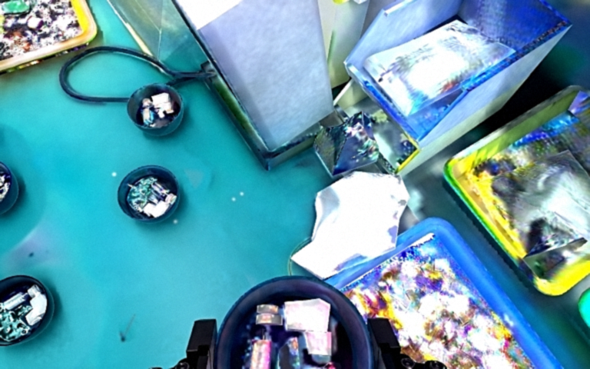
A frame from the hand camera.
Q: How far does the yellow parts tray at (20, 59) lie from the point of view of this shot?
[A] 84.3 inches
[B] 9.5 inches
[C] 40.8 inches
[D] 19.7 inches
A: [D]
Q: The point at (105, 140) and the point at (337, 11): which one is nearer to the camera?
[A] the point at (337, 11)
[B] the point at (105, 140)
A: [A]
Q: Where along the depth axis is the blue parts tray at (516, 322), counting from the camera?
[A] 27.7 inches
[B] 16.0 inches
A: [B]
Q: In three-dimensional space, how far apart are the yellow parts tray at (20, 59) and the point at (493, 207)?
[A] 35.8 inches
[B] 22.6 inches
[C] 56.6 inches
[D] 14.3 inches
A: [B]
Q: In this photo, does the white cloth at (372, 216) lie less than 13 inches from the point the shot was taken from?
[A] No
[B] Yes
A: [A]
Q: What's the depth to the point at (493, 207)?
[A] 5.4 inches
[B] 10.1 inches
[C] 18.8 inches
A: [C]
Q: If you measured from the camera, how much farther would the point at (203, 242) be than the point at (509, 65)?
[A] 2.7 inches
[B] 1.4 inches
A: [A]
Q: Could you tell me how far apart the point at (105, 140) and the blue parts tray at (516, 322) really are?
[A] 18.9 inches
[B] 40.4 inches
A: [A]
